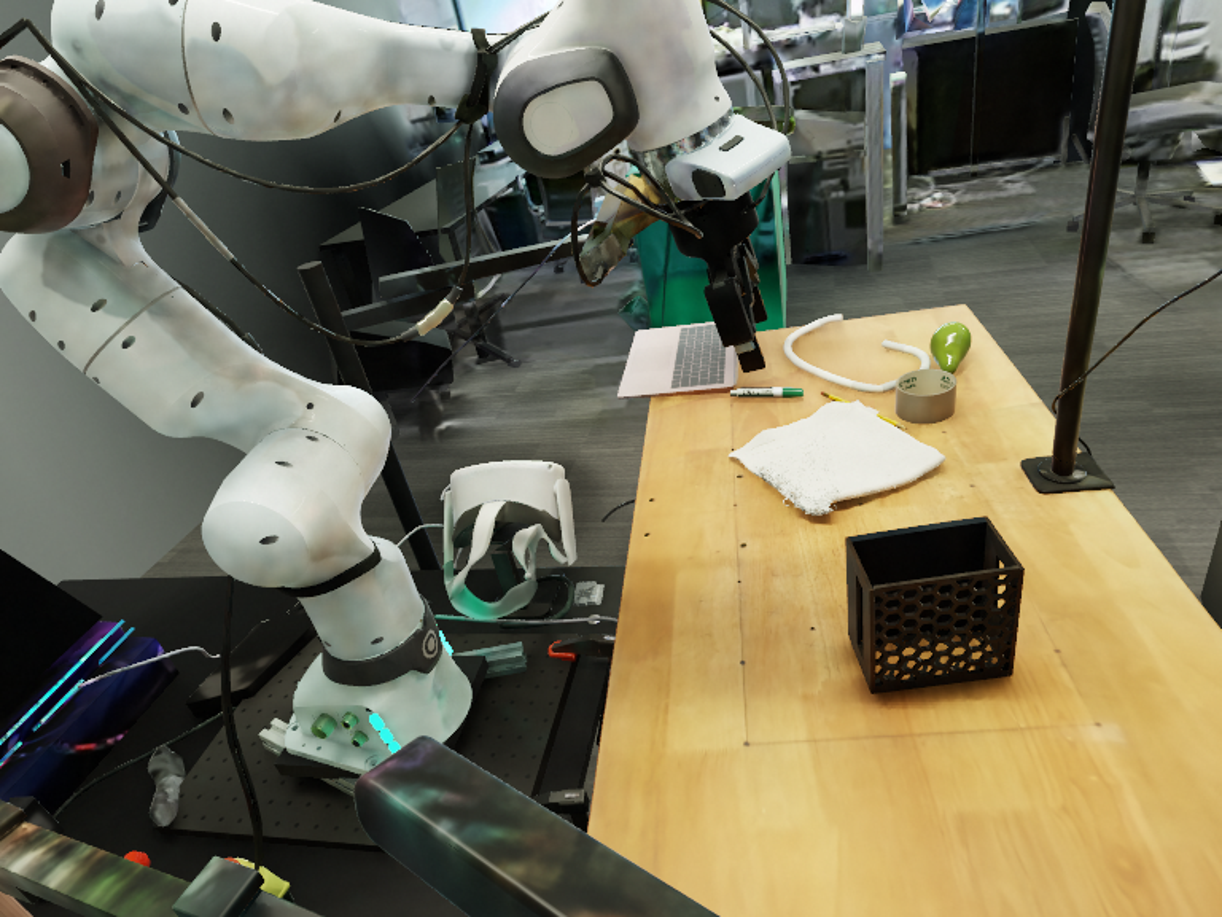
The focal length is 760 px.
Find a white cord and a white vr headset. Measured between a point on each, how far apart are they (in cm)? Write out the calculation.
White cord: pixel (793, 360), depth ≈ 136.7 cm
White vr headset: pixel (506, 494), depth ≈ 103.3 cm
Difference across the image ≈ 52.1 cm
Depth difference = 136.7 - 103.3 = 33.4 cm
Distance = √(difference across the image² + depth difference²) = √(52.1² + 33.4²) = 61.9 cm
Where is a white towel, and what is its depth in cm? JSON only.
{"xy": [856, 440], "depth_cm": 110.3}
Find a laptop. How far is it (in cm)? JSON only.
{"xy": [705, 354], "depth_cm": 145.6}
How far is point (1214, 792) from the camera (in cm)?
59.9
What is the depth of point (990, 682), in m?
0.725
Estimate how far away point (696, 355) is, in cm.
146.0
